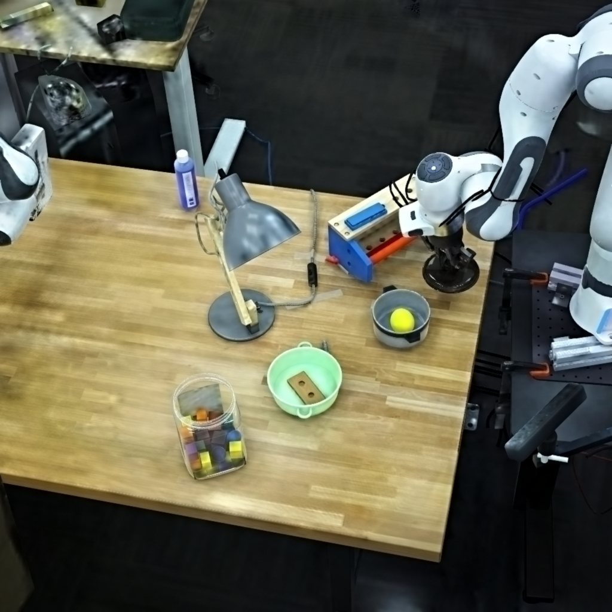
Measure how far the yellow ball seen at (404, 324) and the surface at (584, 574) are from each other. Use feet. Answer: 3.1 ft.
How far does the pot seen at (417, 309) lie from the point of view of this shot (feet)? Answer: 8.4 ft.
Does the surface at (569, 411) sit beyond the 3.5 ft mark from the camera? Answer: Yes.
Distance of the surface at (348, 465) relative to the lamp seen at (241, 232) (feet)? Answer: 1.8 ft.
